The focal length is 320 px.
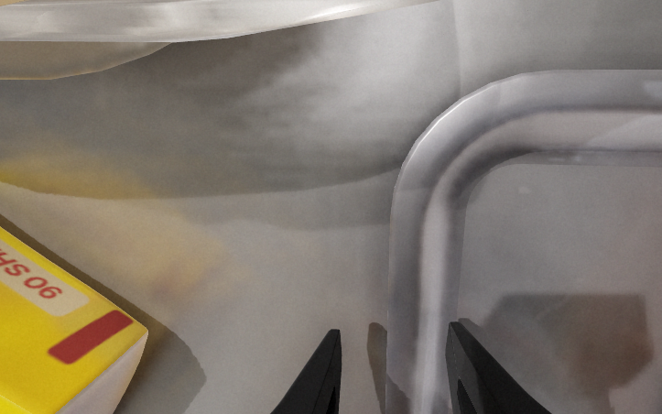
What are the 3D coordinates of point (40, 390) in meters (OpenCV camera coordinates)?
(-0.082, 0.053, 0.105)

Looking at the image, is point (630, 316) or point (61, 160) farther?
point (61, 160)

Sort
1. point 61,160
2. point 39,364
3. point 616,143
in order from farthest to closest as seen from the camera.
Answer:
point 61,160 → point 39,364 → point 616,143

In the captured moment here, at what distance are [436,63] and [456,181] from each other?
0.120ft

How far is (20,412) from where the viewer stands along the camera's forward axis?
0.332ft

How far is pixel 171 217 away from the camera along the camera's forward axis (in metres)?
0.131

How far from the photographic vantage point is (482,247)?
0.097 m

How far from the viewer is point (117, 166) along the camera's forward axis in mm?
131

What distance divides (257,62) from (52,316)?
0.110 m

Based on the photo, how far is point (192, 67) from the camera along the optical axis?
115 mm

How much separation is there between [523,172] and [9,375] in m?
0.160

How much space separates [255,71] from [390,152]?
51 mm

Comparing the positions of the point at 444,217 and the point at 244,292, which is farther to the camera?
the point at 244,292

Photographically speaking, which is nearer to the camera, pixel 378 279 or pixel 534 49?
pixel 534 49

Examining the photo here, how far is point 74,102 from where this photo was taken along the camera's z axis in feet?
0.422

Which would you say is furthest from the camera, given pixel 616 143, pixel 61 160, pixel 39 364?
pixel 61 160

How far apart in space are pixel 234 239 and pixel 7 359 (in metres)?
0.069

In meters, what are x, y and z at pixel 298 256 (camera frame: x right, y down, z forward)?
(-0.010, 0.019, 0.122)

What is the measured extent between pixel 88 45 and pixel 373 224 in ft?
0.279

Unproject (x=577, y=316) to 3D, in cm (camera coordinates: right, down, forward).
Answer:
(8.3, 3.7, 9.5)

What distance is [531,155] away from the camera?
0.087 metres

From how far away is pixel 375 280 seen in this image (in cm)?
11.7

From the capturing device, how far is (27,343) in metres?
0.114
